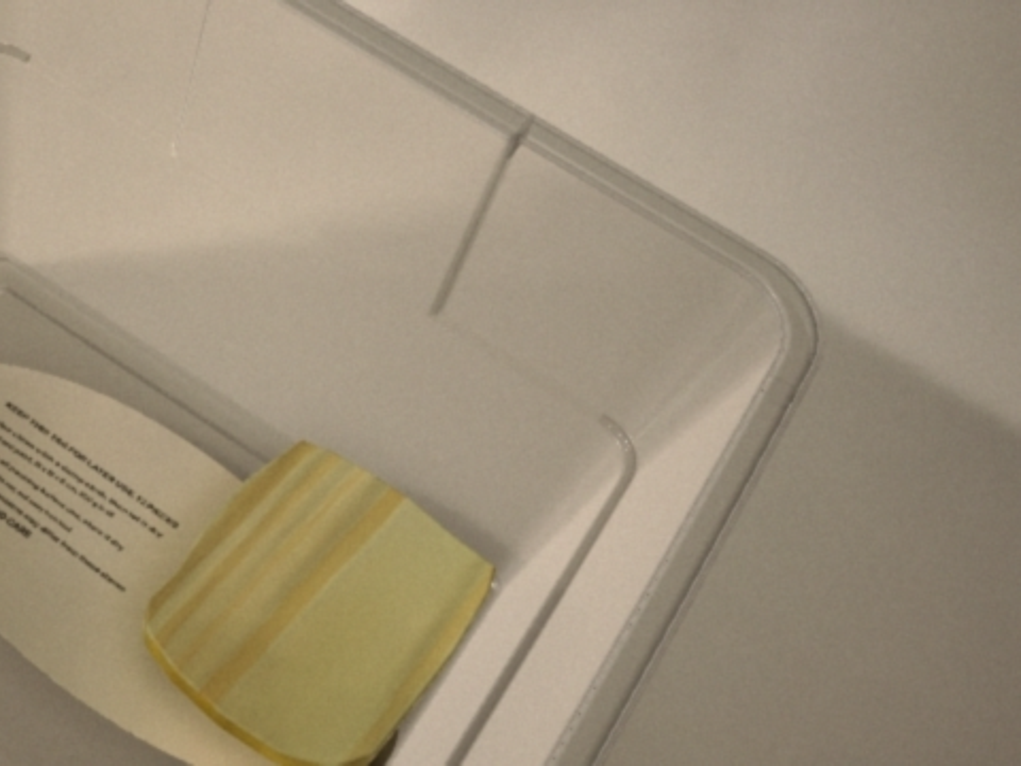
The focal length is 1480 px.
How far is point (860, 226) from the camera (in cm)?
43.5
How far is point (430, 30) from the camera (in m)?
0.448
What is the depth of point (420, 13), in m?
0.451
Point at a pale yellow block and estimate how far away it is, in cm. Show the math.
Pixel: (277, 622)
Opposite edges: (204, 527), (422, 695)
Span in pixels = sqrt((422 - 204)^2 + (695 - 527)^2) = 275 px
Actual span ≈ 6.1 cm
Distance = focal length * actual span / span in pixels = 1480 * 6.1 / 275 = 32.8 cm
